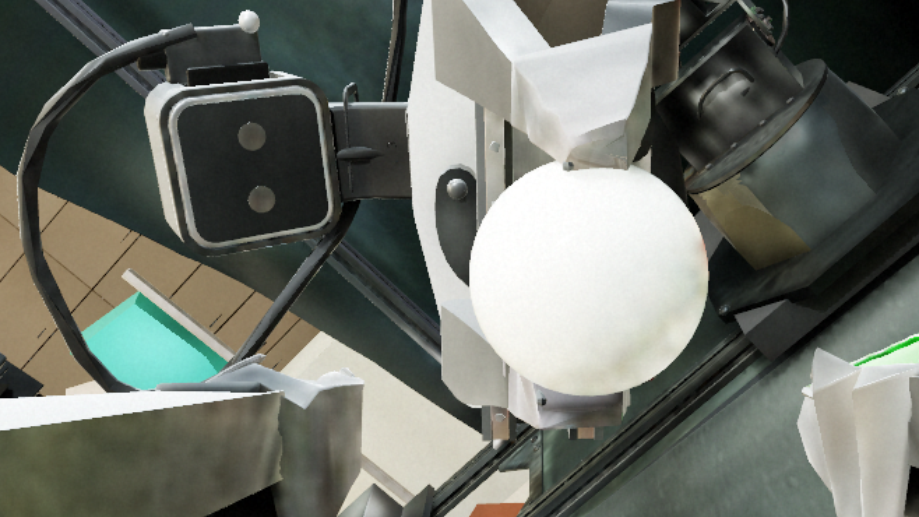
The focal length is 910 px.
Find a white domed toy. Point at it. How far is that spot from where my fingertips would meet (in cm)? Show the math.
Where the fingertips would meet: pixel (580, 387), depth ≈ 12.2 cm
White domed toy: pixel (543, 274), depth ≈ 13.3 cm
Forward = object depth − fingertip depth = 13.3 − 12.2 = 1.1 cm
Right of the fingertips ≈ -0.5 cm
Down from the fingertips ≈ -1.6 cm
Distance = √(forward² + right² + down²) = √(1.1² + (-0.5)² + (-1.6)²) = 2.0 cm
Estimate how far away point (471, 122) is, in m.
0.247
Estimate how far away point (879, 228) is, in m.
0.546
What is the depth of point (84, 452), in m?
0.058
